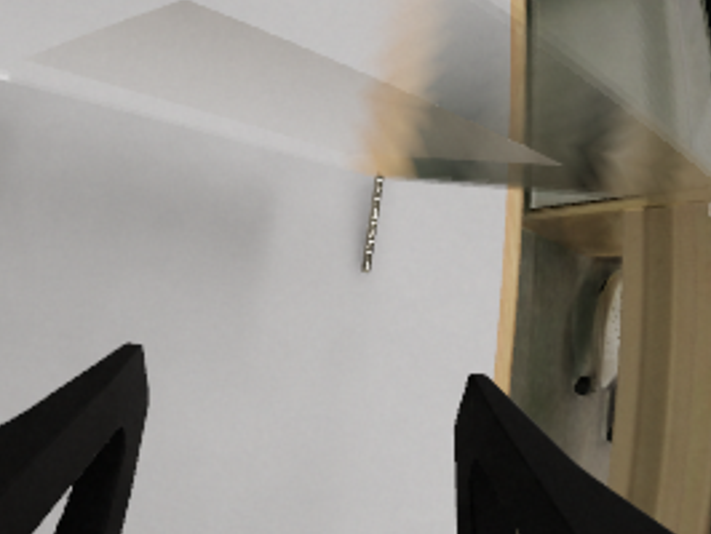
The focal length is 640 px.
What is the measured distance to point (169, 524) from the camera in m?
0.312

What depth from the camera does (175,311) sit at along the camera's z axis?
0.321 m

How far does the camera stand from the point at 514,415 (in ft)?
0.300

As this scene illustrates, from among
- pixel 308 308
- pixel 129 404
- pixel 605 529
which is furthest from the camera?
pixel 308 308

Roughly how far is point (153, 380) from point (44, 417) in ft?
0.814

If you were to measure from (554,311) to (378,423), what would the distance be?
5.250 feet

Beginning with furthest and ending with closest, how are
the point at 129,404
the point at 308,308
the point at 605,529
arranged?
the point at 308,308, the point at 129,404, the point at 605,529

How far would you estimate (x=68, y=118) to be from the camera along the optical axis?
0.280m

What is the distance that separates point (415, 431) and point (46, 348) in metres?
0.269

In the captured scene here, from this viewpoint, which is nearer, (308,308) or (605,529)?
(605,529)

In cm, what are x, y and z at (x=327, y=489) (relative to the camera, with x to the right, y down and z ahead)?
(-1.7, 14.2, 39.0)

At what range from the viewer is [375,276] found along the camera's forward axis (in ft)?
1.402

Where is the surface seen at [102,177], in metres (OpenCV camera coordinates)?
(-0.123, -0.042, 0.294)

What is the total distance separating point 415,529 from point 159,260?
0.279 meters

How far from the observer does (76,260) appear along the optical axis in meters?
0.284

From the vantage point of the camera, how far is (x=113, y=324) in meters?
0.296

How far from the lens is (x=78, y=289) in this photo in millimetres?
284

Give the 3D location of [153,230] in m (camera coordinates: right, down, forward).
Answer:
(-0.102, -0.017, 0.314)

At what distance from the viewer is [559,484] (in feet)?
0.237

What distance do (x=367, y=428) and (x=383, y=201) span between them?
0.504 ft

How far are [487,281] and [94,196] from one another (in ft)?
1.092
